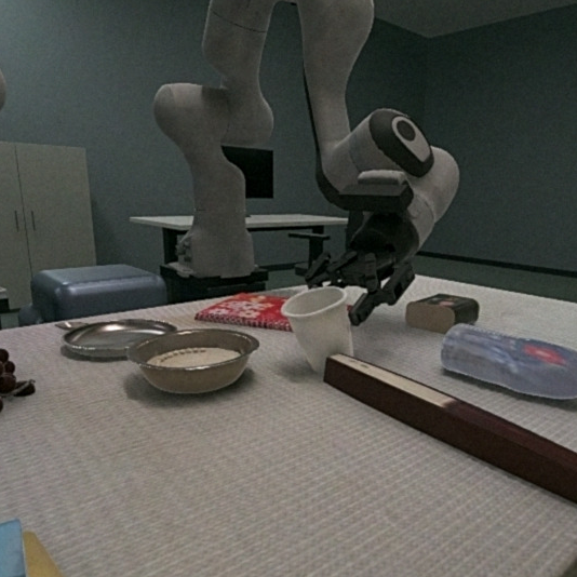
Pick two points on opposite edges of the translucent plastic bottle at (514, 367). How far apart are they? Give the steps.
Physical size ≈ 5.8 cm
Endpoints: (509, 388), (522, 337)
Apparent size = √((522 - 509)² + (388 - 337)²) = 53 px
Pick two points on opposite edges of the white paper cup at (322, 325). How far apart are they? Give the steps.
Physical size ≈ 6.5 cm
Endpoints: (297, 340), (347, 312)
Apparent size = √((347 - 297)² + (340 - 312)²) = 57 px
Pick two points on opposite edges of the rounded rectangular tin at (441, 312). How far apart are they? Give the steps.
Physical size ≈ 12.1 cm
Endpoints: (406, 307), (477, 319)
Apparent size = √((477 - 406)² + (319 - 307)²) = 72 px
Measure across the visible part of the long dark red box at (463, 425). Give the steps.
Physical size ≈ 4.1 cm
Endpoints: (453, 447), (473, 404)
Apparent size = √((473 - 453)² + (447 - 404)²) = 47 px
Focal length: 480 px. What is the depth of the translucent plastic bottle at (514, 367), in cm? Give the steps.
Distance = focal length · physical size / apparent size = 480 · 5.8 / 53 = 52.5 cm
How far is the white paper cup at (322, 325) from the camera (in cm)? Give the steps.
Distance = focal length · physical size / apparent size = 480 · 6.5 / 57 = 54.7 cm
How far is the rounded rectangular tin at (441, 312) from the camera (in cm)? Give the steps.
Distance = focal length · physical size / apparent size = 480 · 12.1 / 72 = 80.7 cm
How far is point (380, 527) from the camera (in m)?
0.308
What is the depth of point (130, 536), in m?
0.294
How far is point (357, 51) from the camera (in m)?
0.738
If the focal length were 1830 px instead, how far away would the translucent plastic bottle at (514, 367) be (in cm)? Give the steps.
Distance = focal length · physical size / apparent size = 1830 · 5.8 / 53 = 200.3 cm
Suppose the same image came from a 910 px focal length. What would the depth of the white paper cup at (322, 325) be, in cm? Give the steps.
Distance = focal length · physical size / apparent size = 910 · 6.5 / 57 = 103.8 cm
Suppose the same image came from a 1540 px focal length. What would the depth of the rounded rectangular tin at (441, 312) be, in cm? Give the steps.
Distance = focal length · physical size / apparent size = 1540 · 12.1 / 72 = 258.8 cm
